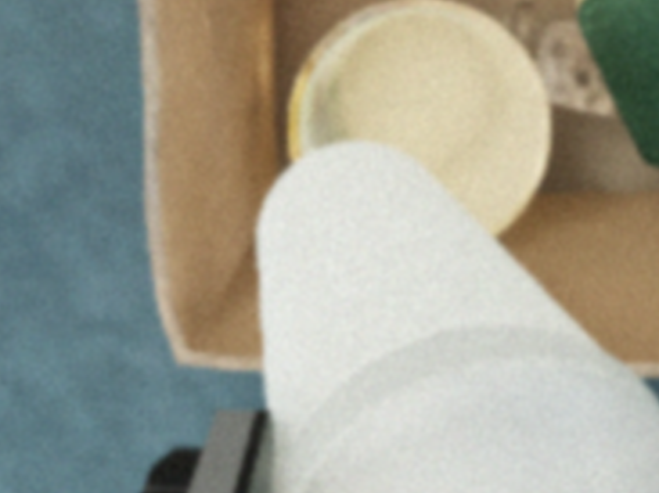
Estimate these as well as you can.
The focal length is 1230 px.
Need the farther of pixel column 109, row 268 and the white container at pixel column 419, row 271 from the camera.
Pixel column 109, row 268
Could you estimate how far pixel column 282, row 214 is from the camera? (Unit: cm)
22.2 cm
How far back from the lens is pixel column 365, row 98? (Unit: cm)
41.2 cm
